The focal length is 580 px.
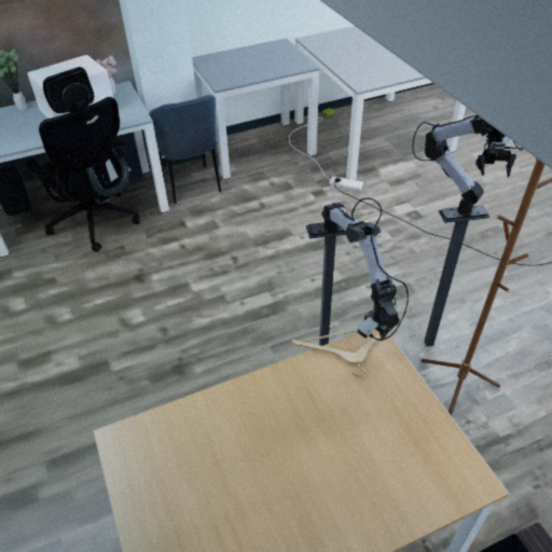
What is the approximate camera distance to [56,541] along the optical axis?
2.561 metres

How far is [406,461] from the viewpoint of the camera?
199.8 centimetres

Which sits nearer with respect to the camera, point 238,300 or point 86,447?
point 86,447

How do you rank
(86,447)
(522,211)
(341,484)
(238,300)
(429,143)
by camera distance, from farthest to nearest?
1. (238,300)
2. (86,447)
3. (429,143)
4. (522,211)
5. (341,484)

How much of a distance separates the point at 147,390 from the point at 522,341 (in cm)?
212.1

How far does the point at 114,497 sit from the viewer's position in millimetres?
1927

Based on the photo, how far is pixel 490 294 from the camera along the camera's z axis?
2536 millimetres

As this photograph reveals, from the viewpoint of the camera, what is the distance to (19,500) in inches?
106.14

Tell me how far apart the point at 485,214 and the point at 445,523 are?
137.4 cm

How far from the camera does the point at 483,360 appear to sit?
321.4cm

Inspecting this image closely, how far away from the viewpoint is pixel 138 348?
331.7 centimetres

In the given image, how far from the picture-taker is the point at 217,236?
157.35 inches

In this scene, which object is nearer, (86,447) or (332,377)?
(332,377)

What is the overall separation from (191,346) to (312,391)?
1.277 meters

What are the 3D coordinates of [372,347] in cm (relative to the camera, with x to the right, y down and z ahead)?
(39.2, 29.1, 235.1)

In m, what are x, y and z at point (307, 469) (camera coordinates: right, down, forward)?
(0.109, 0.663, 1.985)

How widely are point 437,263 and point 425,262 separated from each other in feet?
0.248
